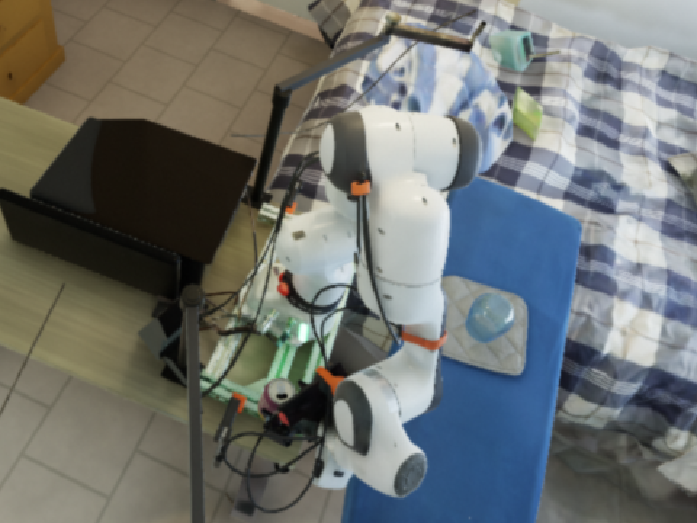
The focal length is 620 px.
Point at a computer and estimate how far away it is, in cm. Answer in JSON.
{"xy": [164, 215], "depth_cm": 133.7}
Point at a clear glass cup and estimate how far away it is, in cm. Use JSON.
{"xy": [490, 318], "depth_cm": 128.2}
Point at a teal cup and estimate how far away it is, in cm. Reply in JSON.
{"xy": [507, 51], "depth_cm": 220.1}
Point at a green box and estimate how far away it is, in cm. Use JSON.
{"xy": [527, 119], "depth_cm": 195.5}
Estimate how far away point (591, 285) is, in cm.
170.5
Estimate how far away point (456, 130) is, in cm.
81.4
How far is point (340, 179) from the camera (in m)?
0.806
